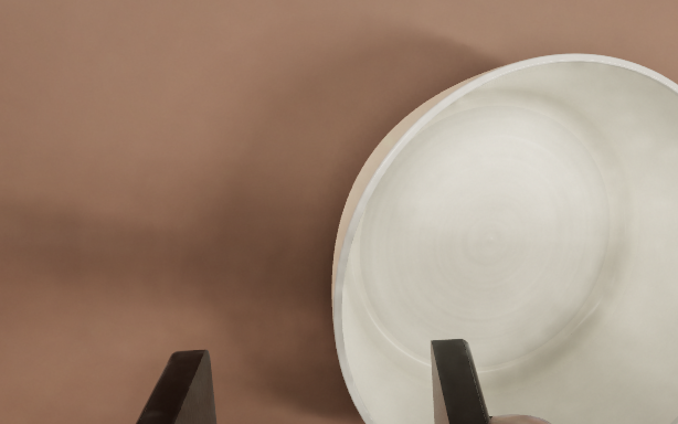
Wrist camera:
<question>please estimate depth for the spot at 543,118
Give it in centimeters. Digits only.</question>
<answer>23.7</answer>
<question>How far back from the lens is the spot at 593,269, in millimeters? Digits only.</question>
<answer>255</answer>
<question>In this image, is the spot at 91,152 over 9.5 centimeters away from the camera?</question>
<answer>Yes</answer>
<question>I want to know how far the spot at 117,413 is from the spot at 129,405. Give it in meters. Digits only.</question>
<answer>0.004</answer>
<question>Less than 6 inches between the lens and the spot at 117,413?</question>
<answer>No</answer>
